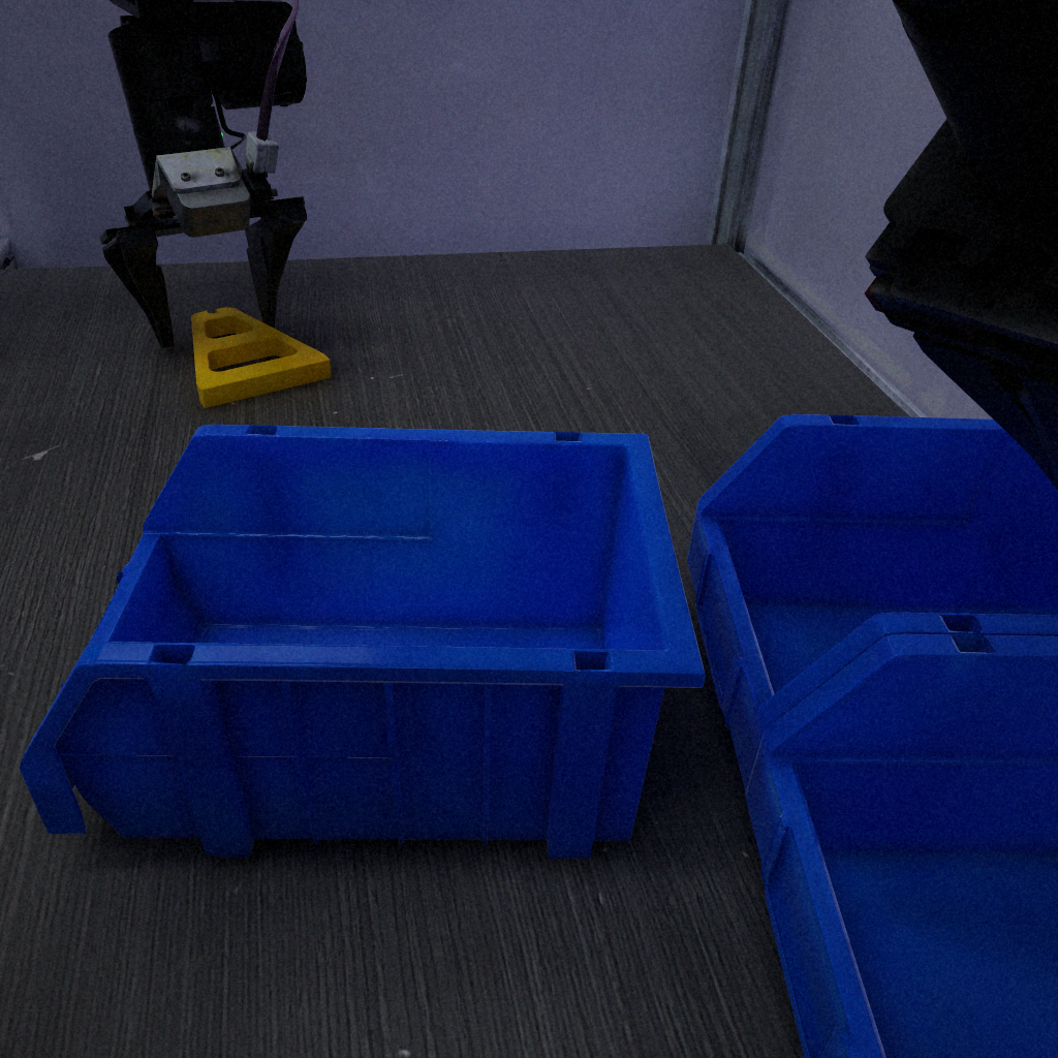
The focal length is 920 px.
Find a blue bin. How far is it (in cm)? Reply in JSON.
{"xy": [460, 562], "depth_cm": 45.0}
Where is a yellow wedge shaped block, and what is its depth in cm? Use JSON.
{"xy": [274, 378], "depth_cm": 66.0}
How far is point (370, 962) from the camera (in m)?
0.336
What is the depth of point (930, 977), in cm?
33.7
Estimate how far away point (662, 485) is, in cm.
59.1
